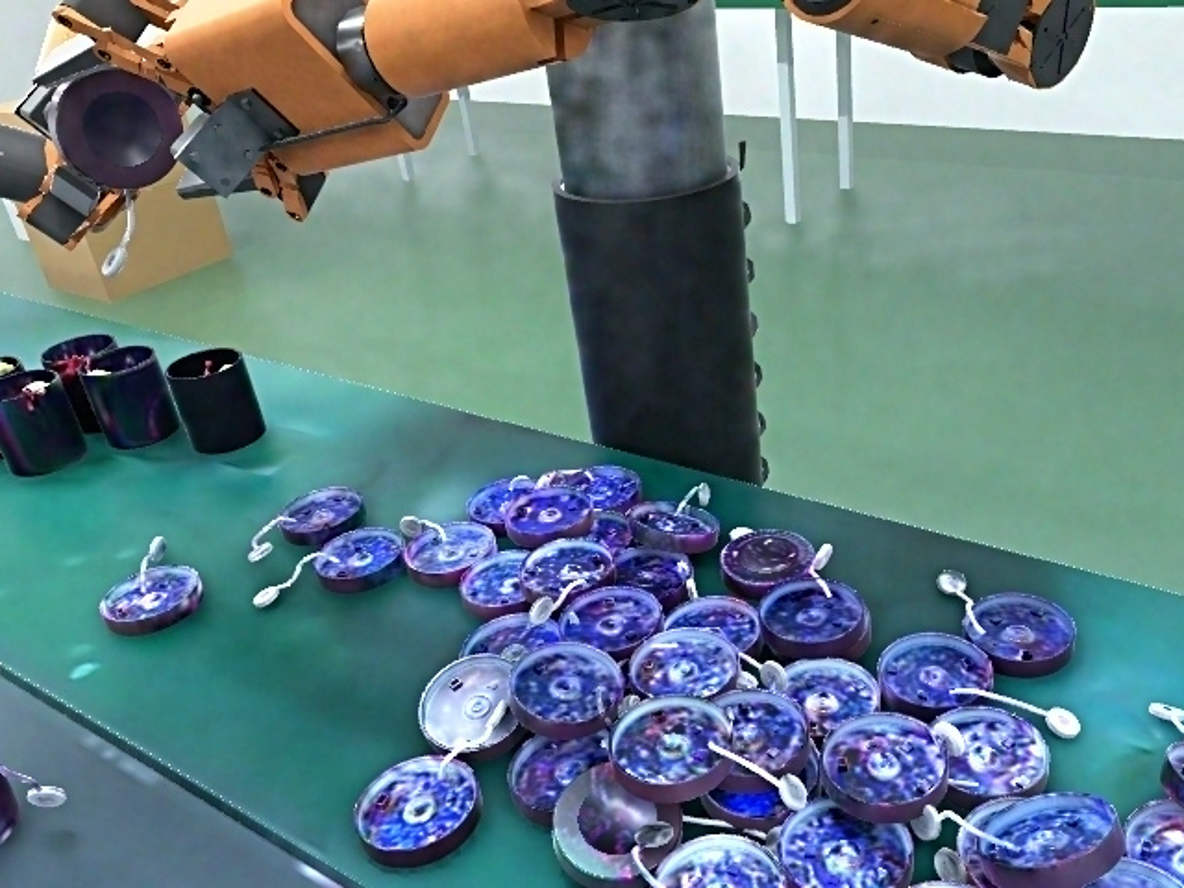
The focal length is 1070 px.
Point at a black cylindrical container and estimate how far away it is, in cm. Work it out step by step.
Pixel: (204, 406)
Endpoints: (199, 351), (232, 451)
Size in pixels = √((232 - 199)² + (451 - 351)²) = 105 px
Physical size ≈ 9.3 cm
Depth = focal length × physical size / size in pixels = 1070 × 9.3 / 105 = 94.8 cm
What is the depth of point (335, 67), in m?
0.43
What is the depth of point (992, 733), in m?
0.55
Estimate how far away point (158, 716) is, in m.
0.62
